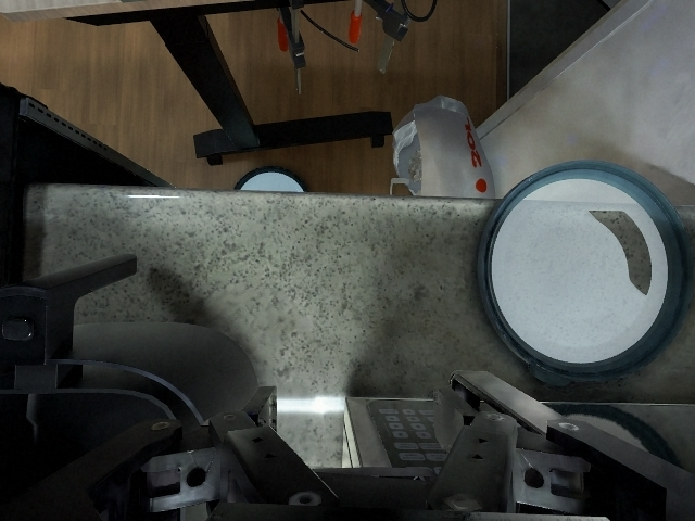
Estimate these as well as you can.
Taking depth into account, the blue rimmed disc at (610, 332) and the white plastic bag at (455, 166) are 69cm apart.
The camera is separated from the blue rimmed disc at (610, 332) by 43cm.
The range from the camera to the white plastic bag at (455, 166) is 101cm.
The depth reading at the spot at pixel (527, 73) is 134cm.
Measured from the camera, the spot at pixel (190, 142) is 122cm away.
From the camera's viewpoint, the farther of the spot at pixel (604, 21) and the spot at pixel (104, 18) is the spot at pixel (604, 21).
